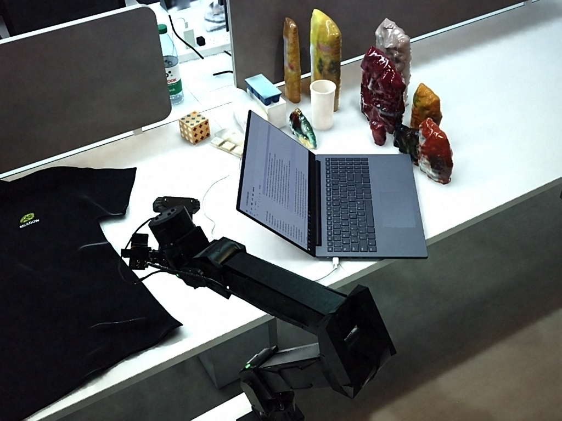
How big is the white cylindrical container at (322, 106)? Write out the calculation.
Physical size ≈ 13.1 cm
Opposite edges: (322, 80), (322, 130)
Size in the image = 130 - 80 = 50 px
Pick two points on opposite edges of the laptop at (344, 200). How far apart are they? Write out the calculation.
Physical size ≈ 41.9 cm
Opposite edges: (240, 171), (422, 222)
Size in the image = √((422 - 240)² + (222 - 171)²) = 189 px
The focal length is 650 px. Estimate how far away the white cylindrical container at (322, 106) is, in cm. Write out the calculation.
Depth = focal length × physical size / size in the image = 650 × 13.1 / 50 = 170.3 cm
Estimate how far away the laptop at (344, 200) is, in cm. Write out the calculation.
Depth = focal length × physical size / size in the image = 650 × 41.9 / 189 = 144.1 cm
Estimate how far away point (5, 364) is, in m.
1.21
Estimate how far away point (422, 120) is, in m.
1.63
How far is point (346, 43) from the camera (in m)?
1.91
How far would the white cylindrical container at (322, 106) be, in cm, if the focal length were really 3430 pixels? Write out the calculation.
Depth = focal length × physical size / size in the image = 3430 × 13.1 / 50 = 898.7 cm
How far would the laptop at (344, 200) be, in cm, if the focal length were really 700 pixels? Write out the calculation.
Depth = focal length × physical size / size in the image = 700 × 41.9 / 189 = 155.2 cm
